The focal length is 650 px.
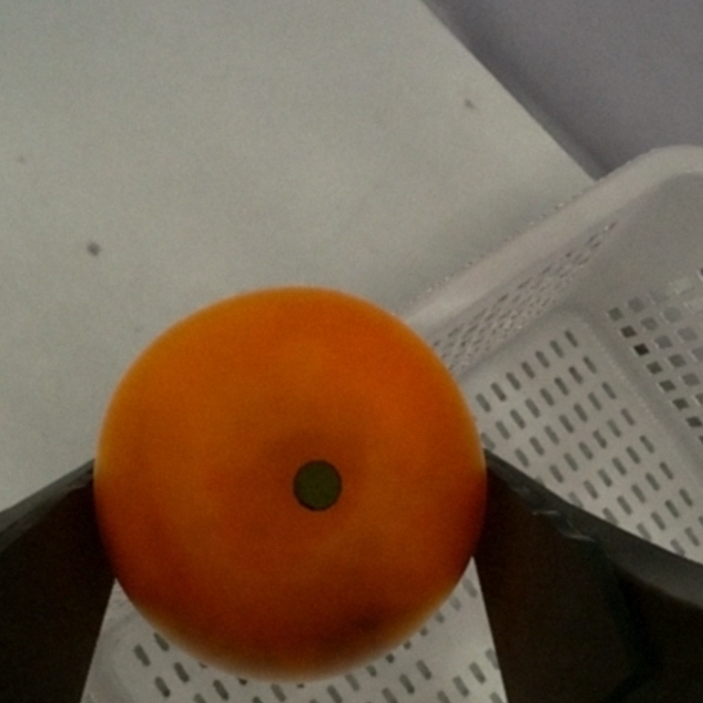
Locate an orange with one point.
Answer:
[243, 554]

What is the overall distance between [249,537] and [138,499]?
0.020 metres

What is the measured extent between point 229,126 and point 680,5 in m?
0.209

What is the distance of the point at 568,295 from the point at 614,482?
0.311 ft

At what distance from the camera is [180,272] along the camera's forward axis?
30.9 centimetres

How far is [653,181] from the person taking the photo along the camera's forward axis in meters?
0.232

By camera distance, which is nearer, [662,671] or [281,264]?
[662,671]

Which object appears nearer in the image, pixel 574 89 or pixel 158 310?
pixel 158 310

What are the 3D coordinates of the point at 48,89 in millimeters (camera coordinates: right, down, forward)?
(-150, -129, 312)

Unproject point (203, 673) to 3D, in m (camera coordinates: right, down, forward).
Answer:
(-0.065, 0.140, 0.281)

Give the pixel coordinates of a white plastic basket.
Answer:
[700, 220]

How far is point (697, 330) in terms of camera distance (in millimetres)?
285

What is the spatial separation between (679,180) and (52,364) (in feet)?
0.893

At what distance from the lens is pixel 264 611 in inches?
3.88

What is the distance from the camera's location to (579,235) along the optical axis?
0.741ft

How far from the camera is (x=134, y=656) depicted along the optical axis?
278 millimetres

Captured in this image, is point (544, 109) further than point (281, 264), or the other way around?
point (544, 109)

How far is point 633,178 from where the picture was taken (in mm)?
231

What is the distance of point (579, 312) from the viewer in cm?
33.0
